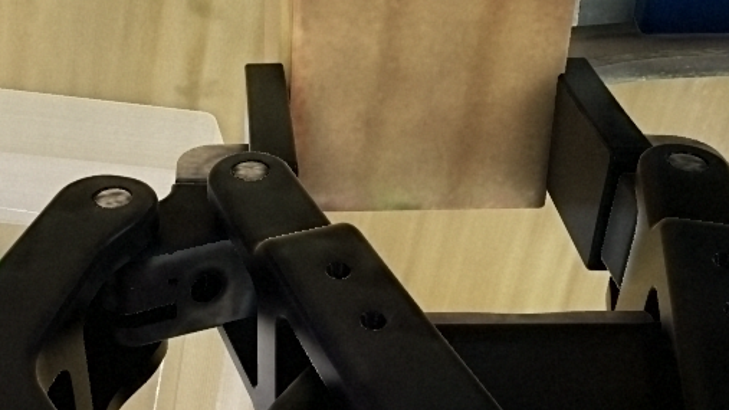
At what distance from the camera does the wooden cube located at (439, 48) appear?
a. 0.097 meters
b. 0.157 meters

b. 0.157 meters

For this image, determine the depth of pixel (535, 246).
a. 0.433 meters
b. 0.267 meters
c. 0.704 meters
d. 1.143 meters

a. 0.433 meters

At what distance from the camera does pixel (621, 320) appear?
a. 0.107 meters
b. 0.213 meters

a. 0.107 meters

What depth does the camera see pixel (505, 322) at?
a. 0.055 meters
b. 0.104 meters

b. 0.104 meters

